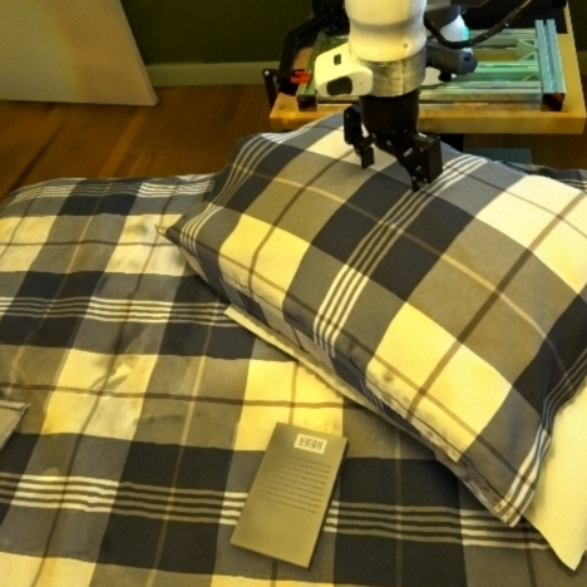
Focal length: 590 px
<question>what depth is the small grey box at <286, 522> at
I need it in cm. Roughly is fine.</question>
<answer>roughly 76cm</answer>
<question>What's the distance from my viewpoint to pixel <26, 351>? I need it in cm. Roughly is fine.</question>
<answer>roughly 100cm</answer>
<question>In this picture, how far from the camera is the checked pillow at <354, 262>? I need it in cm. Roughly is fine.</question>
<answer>roughly 75cm</answer>
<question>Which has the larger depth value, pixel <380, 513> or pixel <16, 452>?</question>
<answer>pixel <16, 452></answer>
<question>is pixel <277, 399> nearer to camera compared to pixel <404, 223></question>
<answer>no</answer>
